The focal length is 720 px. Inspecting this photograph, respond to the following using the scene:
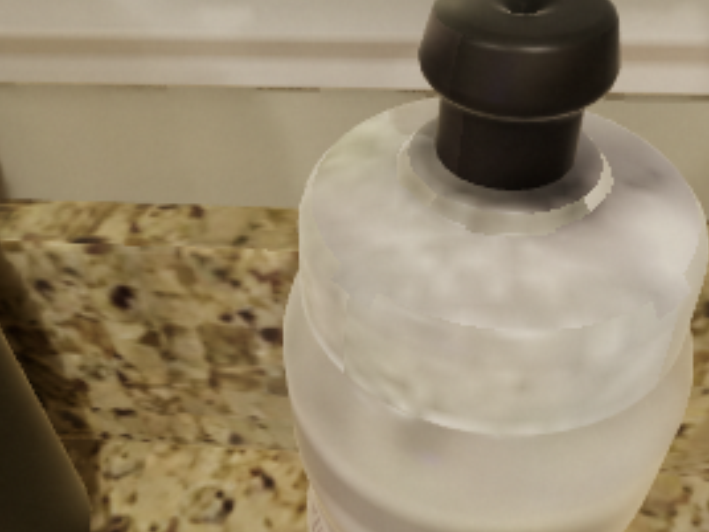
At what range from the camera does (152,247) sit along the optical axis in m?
0.203

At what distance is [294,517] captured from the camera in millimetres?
252

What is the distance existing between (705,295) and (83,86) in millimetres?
178

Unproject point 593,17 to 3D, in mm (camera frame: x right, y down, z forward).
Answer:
(27, -28, 79)

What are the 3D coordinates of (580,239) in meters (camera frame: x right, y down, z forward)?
(0.028, -0.003, 0.090)

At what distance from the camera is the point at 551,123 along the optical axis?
8.4cm

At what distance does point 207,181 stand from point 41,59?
0.054 meters

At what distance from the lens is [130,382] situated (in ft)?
0.813

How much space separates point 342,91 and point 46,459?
0.447 feet

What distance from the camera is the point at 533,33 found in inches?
3.03

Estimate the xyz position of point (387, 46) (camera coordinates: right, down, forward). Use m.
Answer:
(0.008, -0.051, 0.164)

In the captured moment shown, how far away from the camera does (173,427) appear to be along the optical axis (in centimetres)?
26.5

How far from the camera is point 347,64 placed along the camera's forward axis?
0.173 metres

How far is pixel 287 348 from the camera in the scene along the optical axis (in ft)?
0.379

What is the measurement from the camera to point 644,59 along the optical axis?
16.5 cm
